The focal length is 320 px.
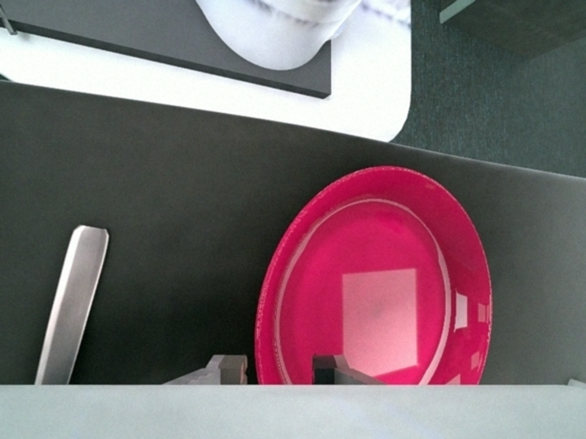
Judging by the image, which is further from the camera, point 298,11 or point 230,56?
point 230,56

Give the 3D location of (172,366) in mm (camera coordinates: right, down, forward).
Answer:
(-58, 72, 155)

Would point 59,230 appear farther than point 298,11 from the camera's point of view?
No

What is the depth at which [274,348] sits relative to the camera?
0.573ft

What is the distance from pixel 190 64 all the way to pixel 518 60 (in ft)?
5.082

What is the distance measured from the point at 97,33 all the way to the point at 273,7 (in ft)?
0.470

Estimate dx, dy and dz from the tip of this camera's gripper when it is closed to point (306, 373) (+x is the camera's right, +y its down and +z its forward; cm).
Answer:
(1.4, 2.0, 3.9)

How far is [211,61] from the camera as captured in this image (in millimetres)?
298

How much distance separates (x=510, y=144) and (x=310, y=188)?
1.412 metres

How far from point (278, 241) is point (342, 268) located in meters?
0.047

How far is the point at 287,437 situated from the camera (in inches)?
2.82

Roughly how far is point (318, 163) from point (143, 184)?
10.0cm

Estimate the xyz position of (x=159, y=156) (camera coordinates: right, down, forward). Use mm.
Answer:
(-65, -31, 155)

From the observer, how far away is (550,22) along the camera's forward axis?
1119 mm

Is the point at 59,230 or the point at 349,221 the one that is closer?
the point at 59,230

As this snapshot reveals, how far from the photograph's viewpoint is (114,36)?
0.262m

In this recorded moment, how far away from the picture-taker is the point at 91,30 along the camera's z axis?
10.03 inches

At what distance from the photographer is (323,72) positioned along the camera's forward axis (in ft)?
1.168

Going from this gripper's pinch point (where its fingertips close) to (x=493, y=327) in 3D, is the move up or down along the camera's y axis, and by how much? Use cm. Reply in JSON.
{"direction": "down", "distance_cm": 2.3}

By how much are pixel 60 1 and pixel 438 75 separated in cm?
113.2

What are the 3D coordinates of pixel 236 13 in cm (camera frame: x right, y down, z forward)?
(-4.9, -17.9, 27.7)

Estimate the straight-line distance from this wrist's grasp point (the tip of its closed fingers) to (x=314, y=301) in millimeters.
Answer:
52

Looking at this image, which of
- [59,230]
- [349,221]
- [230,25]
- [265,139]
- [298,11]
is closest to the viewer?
[59,230]

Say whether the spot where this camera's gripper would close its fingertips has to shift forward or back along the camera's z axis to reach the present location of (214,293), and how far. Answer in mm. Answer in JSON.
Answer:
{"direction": "forward", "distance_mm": 20}

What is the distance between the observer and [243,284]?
173mm

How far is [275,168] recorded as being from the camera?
18.4 cm

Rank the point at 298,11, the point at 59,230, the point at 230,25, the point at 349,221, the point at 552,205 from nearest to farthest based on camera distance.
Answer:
the point at 59,230 < the point at 349,221 < the point at 298,11 < the point at 230,25 < the point at 552,205
